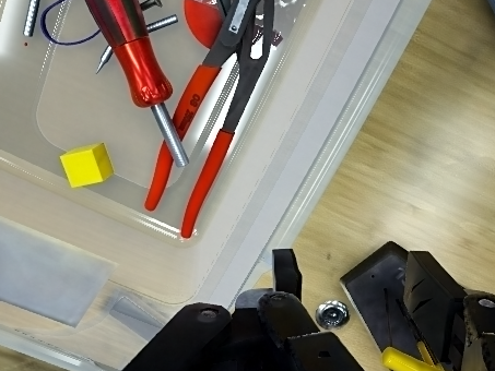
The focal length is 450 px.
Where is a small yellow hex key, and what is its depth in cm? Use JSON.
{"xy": [401, 364], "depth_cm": 28.2}
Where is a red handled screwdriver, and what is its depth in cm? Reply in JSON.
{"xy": [113, 7], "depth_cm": 28.8}
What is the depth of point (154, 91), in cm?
30.8
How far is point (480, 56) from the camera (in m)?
0.334
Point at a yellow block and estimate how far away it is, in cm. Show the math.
Pixel: (79, 172)
Opposite edges: (65, 172), (109, 158)
Size in the image = √((109 − 65)² + (172 − 158)²) = 46 px
Actual size ≈ 3.3 cm
Distance from the camera = focal length × actual size / size in the image = 450 × 3.3 / 46 = 32.3 cm
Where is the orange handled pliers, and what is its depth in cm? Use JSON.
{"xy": [228, 34], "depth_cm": 30.5}
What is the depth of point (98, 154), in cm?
34.0
